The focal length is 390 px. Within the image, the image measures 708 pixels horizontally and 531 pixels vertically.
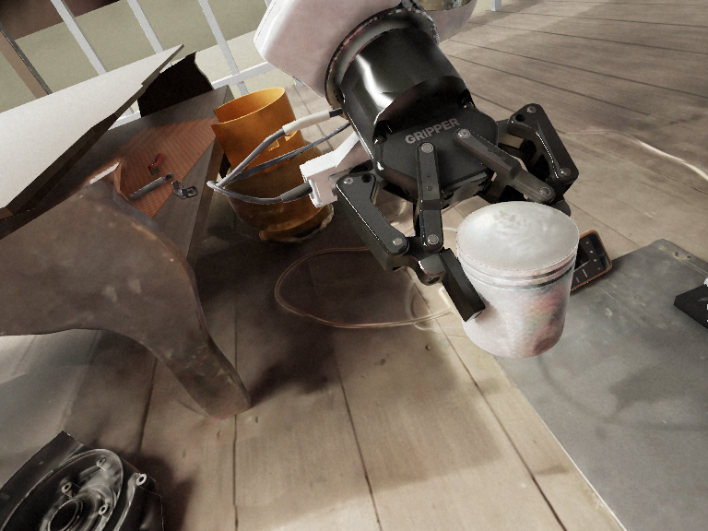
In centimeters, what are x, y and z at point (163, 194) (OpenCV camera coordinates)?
(-33.6, -12.6, 69.6)

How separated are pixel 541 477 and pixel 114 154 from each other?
3.582 ft

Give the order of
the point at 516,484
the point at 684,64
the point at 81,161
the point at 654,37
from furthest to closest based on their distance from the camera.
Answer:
the point at 654,37, the point at 684,64, the point at 81,161, the point at 516,484

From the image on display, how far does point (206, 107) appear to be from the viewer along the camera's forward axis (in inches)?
41.82

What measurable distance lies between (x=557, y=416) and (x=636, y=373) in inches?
4.57

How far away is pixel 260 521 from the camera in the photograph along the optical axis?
1.619 ft

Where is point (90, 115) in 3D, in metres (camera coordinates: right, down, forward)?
(-0.376, -0.214, 0.563)

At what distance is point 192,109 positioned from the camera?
1093mm

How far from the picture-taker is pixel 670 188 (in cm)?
73.6

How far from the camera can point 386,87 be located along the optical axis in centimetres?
23.1

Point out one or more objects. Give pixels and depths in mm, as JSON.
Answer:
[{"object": "ridged cylinder", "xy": [535, 237], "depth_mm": 191}]

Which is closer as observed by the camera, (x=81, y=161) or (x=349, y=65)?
(x=349, y=65)

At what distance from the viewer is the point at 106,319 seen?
1.557 ft

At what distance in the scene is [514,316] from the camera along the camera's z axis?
202 mm

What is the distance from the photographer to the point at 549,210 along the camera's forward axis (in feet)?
0.679

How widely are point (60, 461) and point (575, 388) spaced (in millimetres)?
781

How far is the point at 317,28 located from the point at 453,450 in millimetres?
475

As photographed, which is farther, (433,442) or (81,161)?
(81,161)
